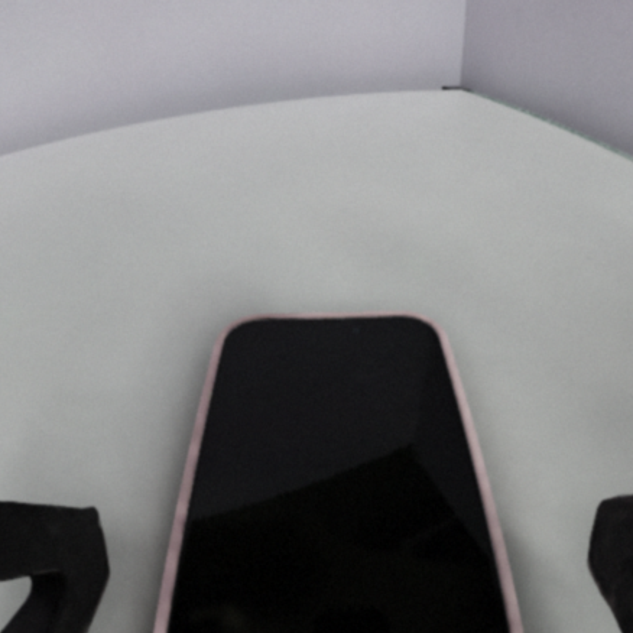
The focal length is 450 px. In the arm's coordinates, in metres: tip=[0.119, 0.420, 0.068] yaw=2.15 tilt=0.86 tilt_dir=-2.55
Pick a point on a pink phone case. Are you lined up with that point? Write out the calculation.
Pink phone case: at (512, 601)
Where the gripper would land if it went straight down: (353, 599)
Gap right in the image ≈ 0.034 m
Gap up in the image ≈ -0.005 m
Image right, in the arm's axes = (cos(yaw), sin(yaw)) = (cos(2.15), sin(2.15)) = (-0.547, 0.837)
Image up, in the arm's axes = (-sin(yaw), cos(yaw)) = (-0.837, -0.547)
Move = gap right × image right + gap up × image up = 0.034 × (-0.547, 0.837) + (-0.005) × (-0.837, -0.547) = (-0.014, 0.031) m
New position = tip + move = (0.119, 0.420) + (-0.014, 0.031) = (0.105, 0.451) m
Length of the move = √((-0.014)² + 0.031²) = 0.034 m
Lined up (within 0.02 m)? 0.034 ≥ 0.02, so no
